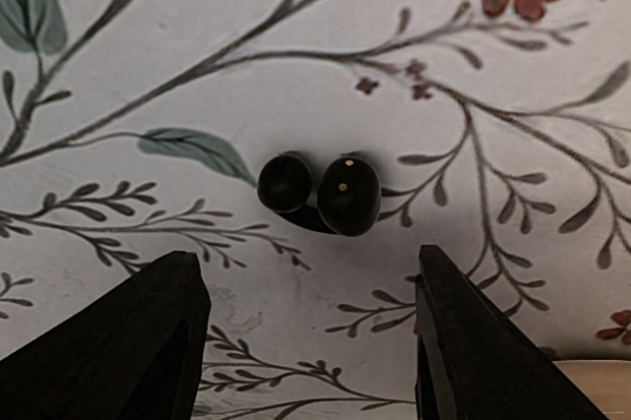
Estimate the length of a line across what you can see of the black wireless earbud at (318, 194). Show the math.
Real span ≈ 2.6 cm
Edge pixels: (257, 193), (380, 197)
Span in pixels = √((380 - 257)² + (197 - 193)²) = 123 px
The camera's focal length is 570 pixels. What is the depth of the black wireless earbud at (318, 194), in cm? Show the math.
Distance = focal length × real span / span in pixels = 570 × 2.6 / 123 = 12.0 cm
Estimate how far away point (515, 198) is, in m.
0.132
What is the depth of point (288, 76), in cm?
11.6
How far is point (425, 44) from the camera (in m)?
0.111
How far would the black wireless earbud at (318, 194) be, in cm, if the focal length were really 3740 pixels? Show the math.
Distance = focal length × real span / span in pixels = 3740 × 2.6 / 123 = 79.1 cm
